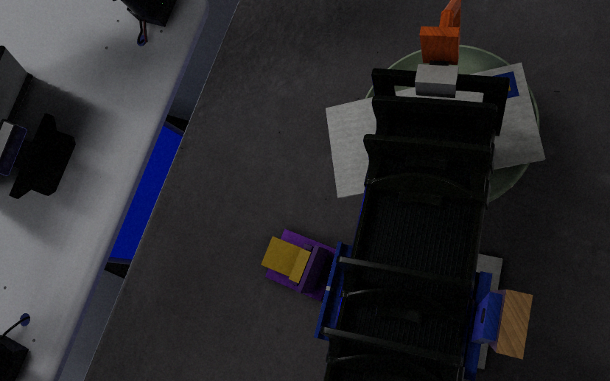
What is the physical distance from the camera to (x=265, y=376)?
59.2cm

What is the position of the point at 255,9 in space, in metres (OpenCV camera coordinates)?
(-0.076, -0.280, 0.723)

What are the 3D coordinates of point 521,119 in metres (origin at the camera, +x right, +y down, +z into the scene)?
(0.227, -0.075, 0.468)

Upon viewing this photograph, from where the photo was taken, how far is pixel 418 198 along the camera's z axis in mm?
418

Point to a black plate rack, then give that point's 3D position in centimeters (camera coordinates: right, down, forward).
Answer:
(391,312), at (7.5, 10.6, 39.0)

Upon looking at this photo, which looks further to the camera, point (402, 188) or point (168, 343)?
point (168, 343)

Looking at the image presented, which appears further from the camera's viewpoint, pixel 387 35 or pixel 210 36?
pixel 210 36

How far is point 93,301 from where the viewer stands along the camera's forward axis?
157.4 cm

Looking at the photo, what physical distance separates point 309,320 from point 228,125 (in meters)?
0.308

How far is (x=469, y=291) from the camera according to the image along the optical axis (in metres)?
0.335

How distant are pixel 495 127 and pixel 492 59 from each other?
128 mm

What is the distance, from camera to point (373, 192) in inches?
17.21

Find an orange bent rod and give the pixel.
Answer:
(441, 40)

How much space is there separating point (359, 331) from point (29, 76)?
73.7cm

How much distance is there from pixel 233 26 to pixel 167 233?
33.4 centimetres

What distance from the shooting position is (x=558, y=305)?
1.671 ft

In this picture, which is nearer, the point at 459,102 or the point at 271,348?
the point at 459,102

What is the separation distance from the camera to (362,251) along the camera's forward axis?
1.379ft

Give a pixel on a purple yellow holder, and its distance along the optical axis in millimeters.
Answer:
(311, 257), 548 millimeters

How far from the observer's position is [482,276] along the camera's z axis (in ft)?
1.260
